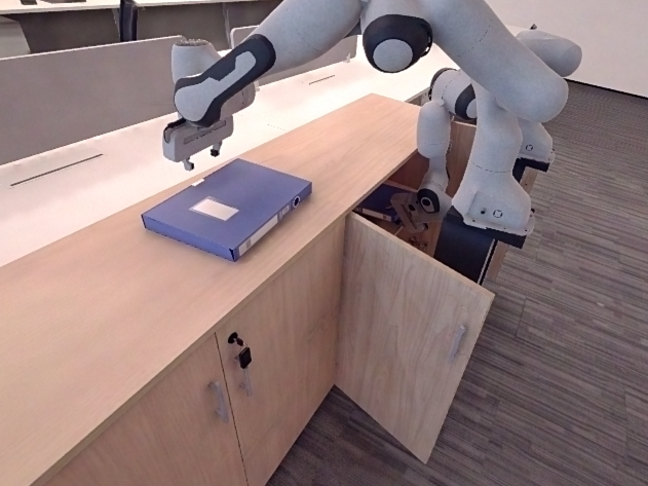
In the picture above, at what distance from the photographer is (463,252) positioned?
3.280ft

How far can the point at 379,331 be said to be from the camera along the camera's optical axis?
1.150 m

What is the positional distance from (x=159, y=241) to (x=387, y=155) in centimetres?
72.2

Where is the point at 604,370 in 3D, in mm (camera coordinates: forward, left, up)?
(1602, -1294, -584)

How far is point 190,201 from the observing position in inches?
36.63

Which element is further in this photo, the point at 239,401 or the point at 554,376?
the point at 554,376

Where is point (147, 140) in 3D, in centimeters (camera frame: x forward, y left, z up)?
(158.7, 65.9, 40.8)

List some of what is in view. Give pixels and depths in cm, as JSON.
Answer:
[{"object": "closed cabinet door", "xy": [288, 357], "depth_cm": 105.2}, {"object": "blue folder", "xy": [225, 198], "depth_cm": 94.5}]

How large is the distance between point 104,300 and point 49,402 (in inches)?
7.29

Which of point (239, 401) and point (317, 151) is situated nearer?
point (239, 401)

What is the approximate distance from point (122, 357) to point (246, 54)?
1.760 ft

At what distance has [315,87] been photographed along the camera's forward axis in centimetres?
221.5

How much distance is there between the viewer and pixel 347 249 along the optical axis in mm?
1085

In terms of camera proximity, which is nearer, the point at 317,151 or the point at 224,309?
the point at 224,309

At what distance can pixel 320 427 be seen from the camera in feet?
4.818

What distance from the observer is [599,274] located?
208.2cm

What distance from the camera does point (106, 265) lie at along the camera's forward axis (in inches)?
32.46

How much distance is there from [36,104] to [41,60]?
0.455 feet
